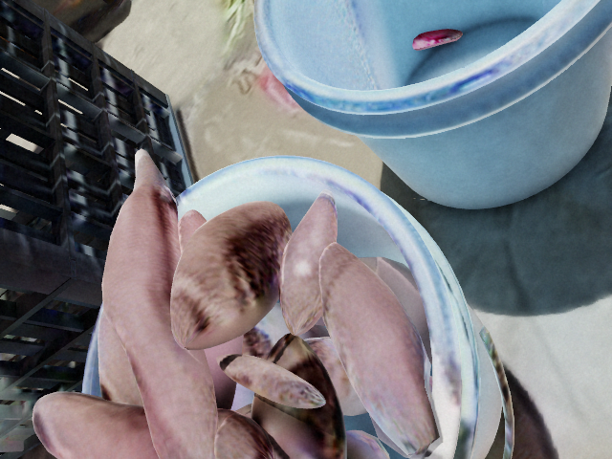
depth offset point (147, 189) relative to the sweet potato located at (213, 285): 8 centimeters.
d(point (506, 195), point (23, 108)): 39 centimeters.
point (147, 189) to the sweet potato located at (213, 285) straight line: 10 centimeters.
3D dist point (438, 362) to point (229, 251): 9 centimeters.
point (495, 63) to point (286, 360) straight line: 15 centimeters.
